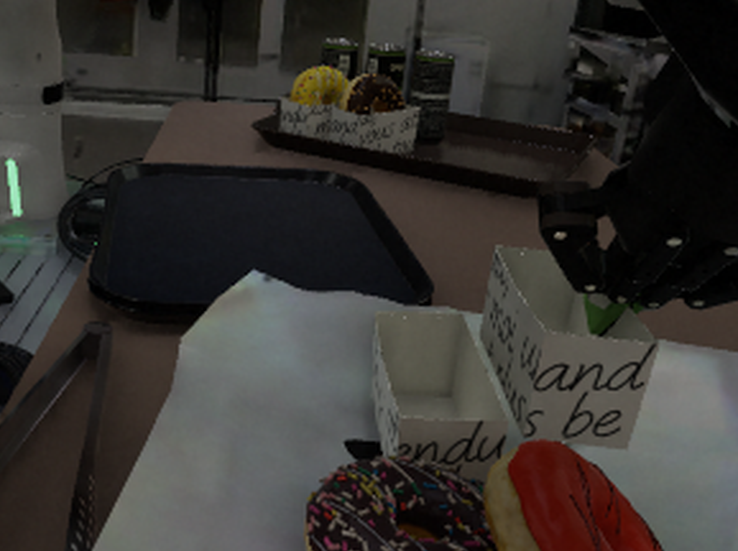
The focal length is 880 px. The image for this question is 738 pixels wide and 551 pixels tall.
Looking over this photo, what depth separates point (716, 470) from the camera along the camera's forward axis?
551 mm

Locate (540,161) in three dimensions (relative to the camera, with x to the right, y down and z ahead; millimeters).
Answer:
(212, -149, 1174)

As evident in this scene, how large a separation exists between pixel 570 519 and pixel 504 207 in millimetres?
656

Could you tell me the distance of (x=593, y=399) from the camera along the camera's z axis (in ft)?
1.439

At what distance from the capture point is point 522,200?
1021 millimetres

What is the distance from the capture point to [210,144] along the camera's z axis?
1104 millimetres

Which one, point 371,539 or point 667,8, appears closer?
point 667,8

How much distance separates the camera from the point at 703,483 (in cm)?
53.8

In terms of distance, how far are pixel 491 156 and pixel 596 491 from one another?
0.818m

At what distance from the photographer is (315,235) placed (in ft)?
2.631

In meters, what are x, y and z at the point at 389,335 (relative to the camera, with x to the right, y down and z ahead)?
(0.009, 0.034, 0.535)

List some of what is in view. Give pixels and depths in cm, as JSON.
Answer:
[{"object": "brown tray", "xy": [534, 154], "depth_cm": 121.0}, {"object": "printed paper box", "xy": [552, 371], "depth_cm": 43.1}]

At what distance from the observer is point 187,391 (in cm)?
44.7

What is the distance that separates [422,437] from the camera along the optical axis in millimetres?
439

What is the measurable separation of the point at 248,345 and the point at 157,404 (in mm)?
67

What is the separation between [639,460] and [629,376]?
131mm
